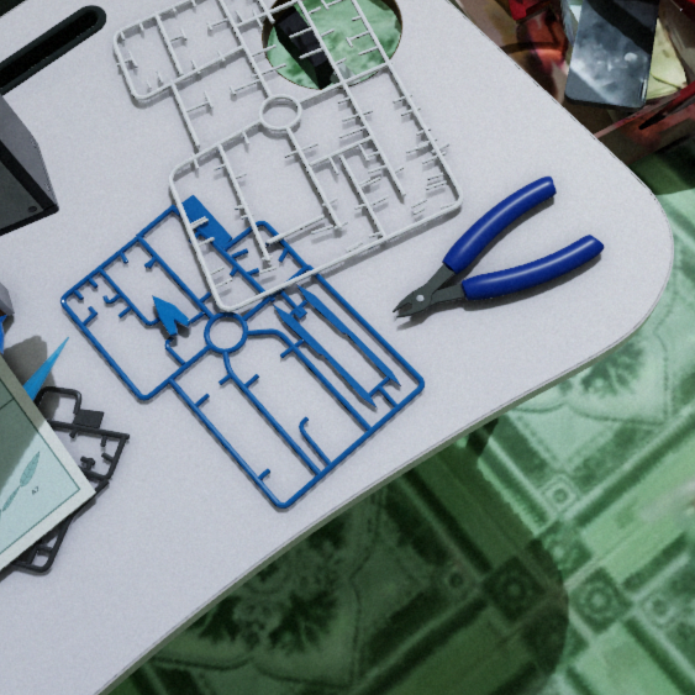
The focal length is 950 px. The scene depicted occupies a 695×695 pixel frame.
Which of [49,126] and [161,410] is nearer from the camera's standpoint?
[161,410]

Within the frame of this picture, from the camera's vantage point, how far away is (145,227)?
1.817ft

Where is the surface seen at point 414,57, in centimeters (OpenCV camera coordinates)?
(4.1, -17.7, 57.6)

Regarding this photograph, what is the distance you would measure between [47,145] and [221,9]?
140mm

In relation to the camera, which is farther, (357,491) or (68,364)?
(68,364)

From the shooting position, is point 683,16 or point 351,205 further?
point 683,16

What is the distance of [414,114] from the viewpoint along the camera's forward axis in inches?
21.95

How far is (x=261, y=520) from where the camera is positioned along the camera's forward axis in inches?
19.35

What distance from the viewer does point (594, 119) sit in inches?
33.86

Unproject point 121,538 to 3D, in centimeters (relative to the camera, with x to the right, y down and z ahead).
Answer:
(-11.7, 9.9, 49.7)

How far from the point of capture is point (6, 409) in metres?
0.522

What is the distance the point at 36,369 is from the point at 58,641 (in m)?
0.148

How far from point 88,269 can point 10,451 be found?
112 mm

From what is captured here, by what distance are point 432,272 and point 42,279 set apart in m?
0.226

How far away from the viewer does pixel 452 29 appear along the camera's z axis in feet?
1.901

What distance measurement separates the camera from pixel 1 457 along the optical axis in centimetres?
51.3

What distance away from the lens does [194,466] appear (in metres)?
0.505
